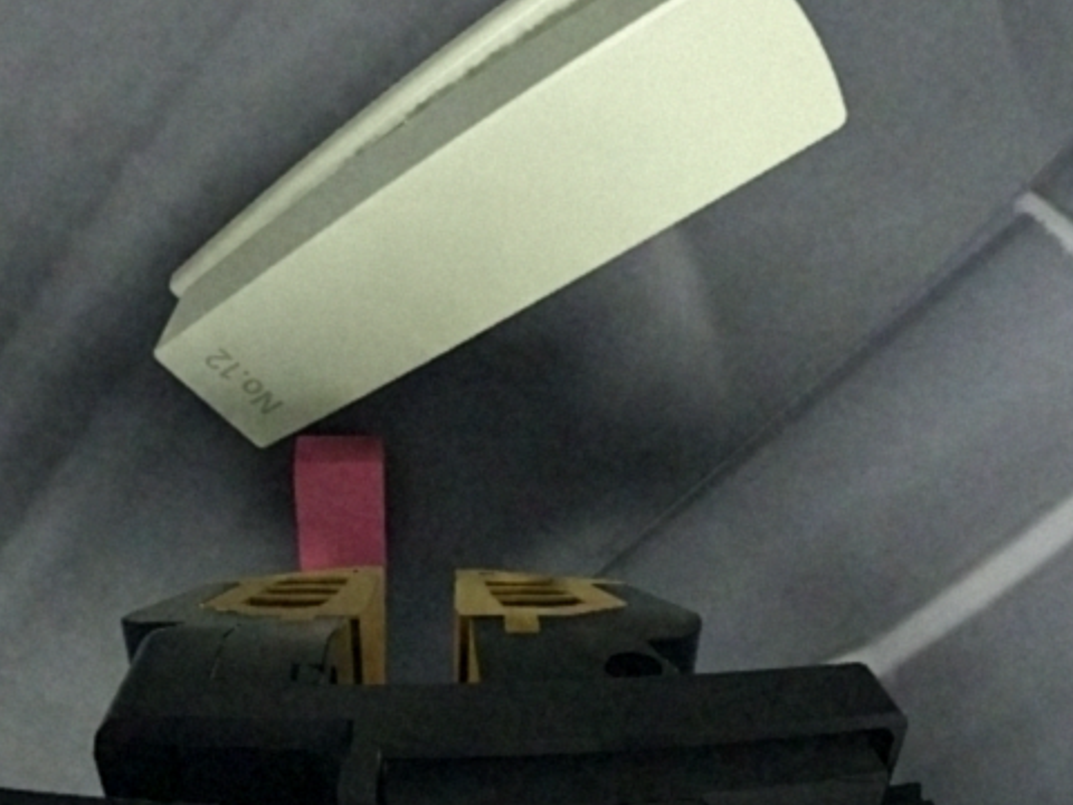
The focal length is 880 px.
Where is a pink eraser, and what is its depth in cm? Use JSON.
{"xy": [354, 475], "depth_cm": 18.8}
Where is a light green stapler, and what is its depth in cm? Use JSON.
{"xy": [437, 177], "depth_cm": 11.1}
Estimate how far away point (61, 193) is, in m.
0.153
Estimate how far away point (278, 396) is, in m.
0.146
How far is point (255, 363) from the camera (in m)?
0.141
